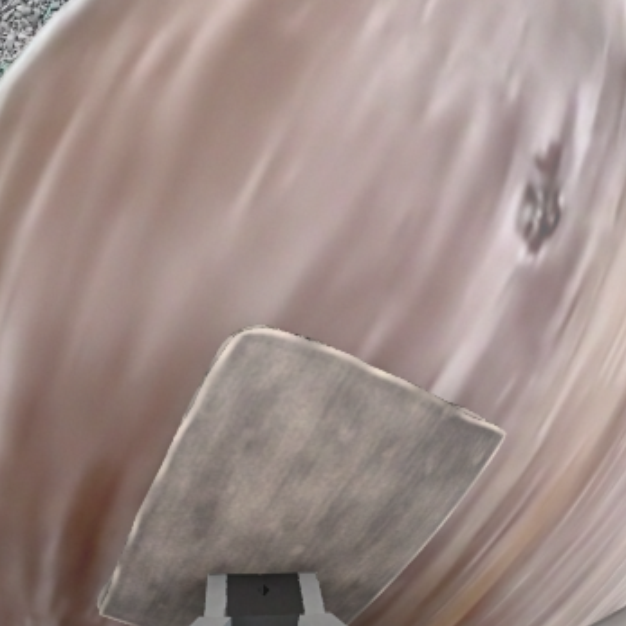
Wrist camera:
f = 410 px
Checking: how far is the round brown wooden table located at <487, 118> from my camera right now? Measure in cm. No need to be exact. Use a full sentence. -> Relative to the camera, the round brown wooden table located at <487, 118> sits at a depth of 8 centimetres.
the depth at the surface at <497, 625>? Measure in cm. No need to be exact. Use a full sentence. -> The surface at <497, 625> sits 13 centimetres from the camera.
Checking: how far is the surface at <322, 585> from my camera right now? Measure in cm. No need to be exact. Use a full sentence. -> The depth of the surface at <322, 585> is 10 centimetres.
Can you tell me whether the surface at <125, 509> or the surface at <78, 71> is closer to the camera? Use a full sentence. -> Between the surface at <78, 71> and the surface at <125, 509>, the nearer to the camera turns out to be the surface at <78, 71>.
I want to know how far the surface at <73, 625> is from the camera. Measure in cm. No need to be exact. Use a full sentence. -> Relative to the camera, the surface at <73, 625> sits at a depth of 10 centimetres.
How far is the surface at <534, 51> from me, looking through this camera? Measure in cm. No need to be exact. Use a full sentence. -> From the viewpoint of this photo, the surface at <534, 51> is 8 centimetres away.
